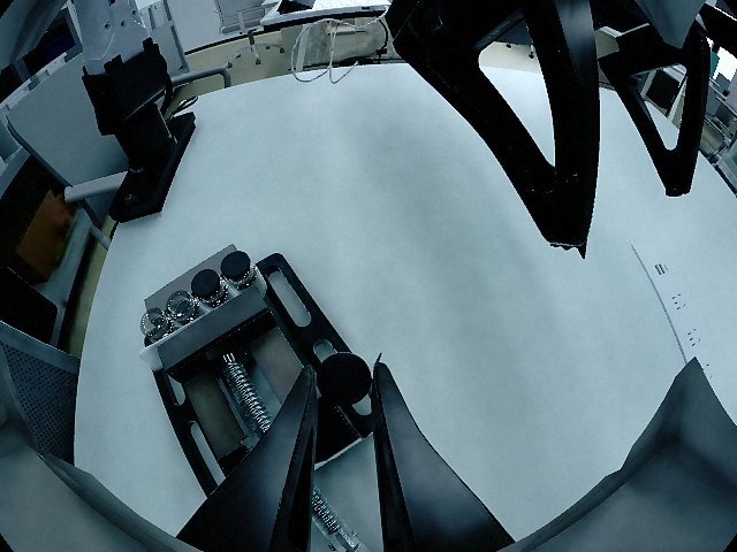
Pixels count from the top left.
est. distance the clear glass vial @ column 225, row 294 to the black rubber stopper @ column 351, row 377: 111 mm.
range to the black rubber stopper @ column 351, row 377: 101 mm.
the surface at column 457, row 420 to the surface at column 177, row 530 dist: 209 mm.
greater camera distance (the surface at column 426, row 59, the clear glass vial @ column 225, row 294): The clear glass vial @ column 225, row 294.
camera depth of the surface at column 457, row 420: 178 mm.
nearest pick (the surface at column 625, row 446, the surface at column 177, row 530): The surface at column 177, row 530.
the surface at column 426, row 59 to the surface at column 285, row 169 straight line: 261 mm.
